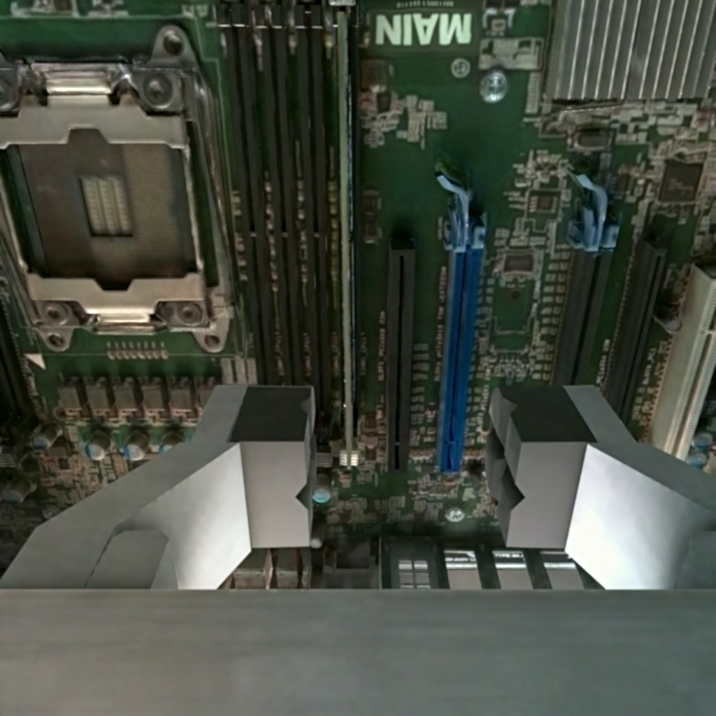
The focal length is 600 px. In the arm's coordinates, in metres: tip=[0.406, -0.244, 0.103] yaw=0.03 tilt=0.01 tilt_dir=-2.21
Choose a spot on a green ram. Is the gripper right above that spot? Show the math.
Green ram: at (347, 149)
Going straight down, the gripper lands at: (381, 226)
Offset right in the image: about -0.010 m
Offset up in the image: about 0.027 m
Image right, in the arm's axes = (cos(yaw), sin(yaw)) = (cos(0.03), sin(0.03)) = (1.000, 0.030)
Image up, in the arm's axes = (-sin(yaw), cos(yaw)) = (-0.030, 1.000)
Move = offset right * image right + offset up * image up = -0.010 * (1.000, 0.030) + 0.027 * (-0.030, 1.000) = (-0.011, 0.027) m
Goal = tip + move = (0.406, -0.244) + (-0.011, 0.027) = (0.395, -0.217) m
Distance to move = sqrt((-0.011)^2 + 0.027^2) = 0.029 m
Lined up (within 0.02 m)? 0.029 >= 0.02, so no
